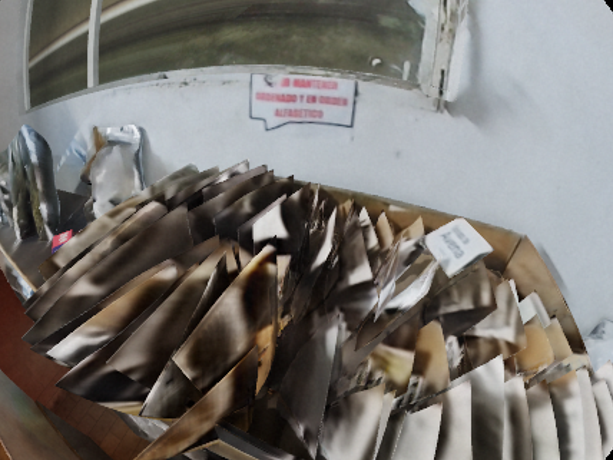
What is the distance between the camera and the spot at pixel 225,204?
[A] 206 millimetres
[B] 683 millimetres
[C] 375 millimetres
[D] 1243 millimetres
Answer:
A
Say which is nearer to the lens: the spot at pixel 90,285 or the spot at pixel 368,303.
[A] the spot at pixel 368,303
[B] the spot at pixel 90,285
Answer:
B
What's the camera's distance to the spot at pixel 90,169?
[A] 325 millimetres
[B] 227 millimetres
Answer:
A
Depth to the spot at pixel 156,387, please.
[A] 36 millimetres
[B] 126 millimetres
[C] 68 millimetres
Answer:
C
